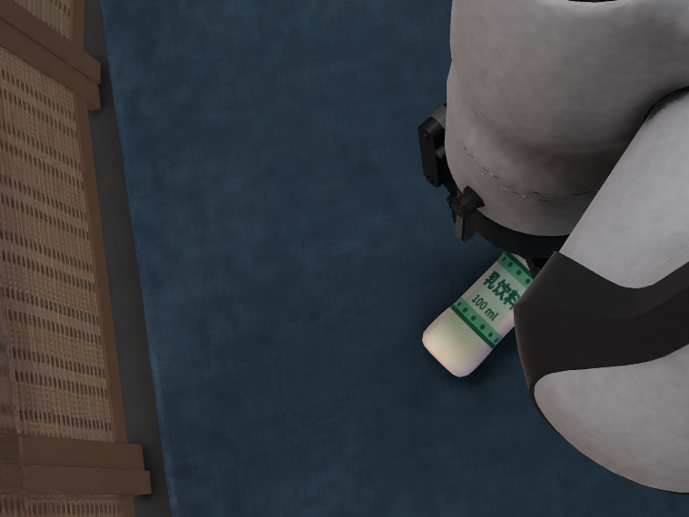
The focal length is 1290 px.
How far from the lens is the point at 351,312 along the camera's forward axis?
32.10 inches

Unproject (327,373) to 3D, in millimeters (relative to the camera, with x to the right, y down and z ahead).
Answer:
(-11, 72, 813)

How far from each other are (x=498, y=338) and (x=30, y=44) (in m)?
0.919

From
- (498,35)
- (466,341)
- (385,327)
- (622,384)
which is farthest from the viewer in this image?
(385,327)

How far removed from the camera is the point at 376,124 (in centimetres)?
83.2

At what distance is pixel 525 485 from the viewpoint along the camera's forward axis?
77.3 cm

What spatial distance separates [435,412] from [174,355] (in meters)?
0.176

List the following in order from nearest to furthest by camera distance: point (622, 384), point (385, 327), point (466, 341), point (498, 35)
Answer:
point (622, 384)
point (498, 35)
point (466, 341)
point (385, 327)

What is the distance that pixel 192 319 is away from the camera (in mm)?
840

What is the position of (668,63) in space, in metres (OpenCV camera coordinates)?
(0.103, -0.062, 0.415)

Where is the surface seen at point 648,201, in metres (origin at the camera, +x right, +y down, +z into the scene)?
(0.095, -0.018, 0.407)

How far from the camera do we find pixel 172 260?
85.0 centimetres

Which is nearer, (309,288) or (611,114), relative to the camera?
(611,114)

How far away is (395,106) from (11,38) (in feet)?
2.509

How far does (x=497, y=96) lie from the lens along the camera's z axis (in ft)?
1.477

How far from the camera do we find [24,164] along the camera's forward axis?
4.696 feet

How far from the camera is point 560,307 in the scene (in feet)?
1.307

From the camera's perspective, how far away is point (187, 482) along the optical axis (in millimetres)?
823

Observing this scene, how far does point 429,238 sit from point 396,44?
13.0cm

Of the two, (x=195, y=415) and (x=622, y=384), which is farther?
(x=195, y=415)

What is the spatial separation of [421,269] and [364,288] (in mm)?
38

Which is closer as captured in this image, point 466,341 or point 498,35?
point 498,35

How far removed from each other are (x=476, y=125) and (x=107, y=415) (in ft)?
3.602
